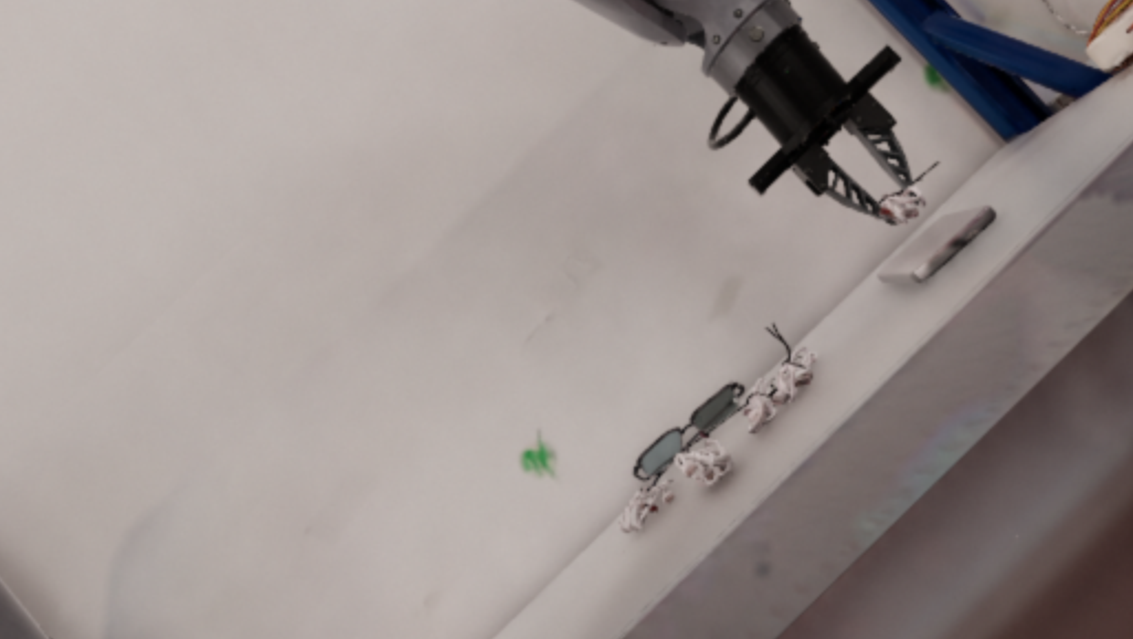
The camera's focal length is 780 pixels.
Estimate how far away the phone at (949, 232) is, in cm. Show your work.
True size ≈ 8.6 cm
Edges: (895, 282), (981, 205)
Size in the image = sqrt((981 - 895)^2 + (282 - 205)^2) = 115 px
Depth = focal length * true size / size in the image = 780 * 8.6 / 115 = 58.3 cm
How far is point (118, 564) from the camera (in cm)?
80.3
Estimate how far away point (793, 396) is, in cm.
57.7
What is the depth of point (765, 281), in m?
0.822
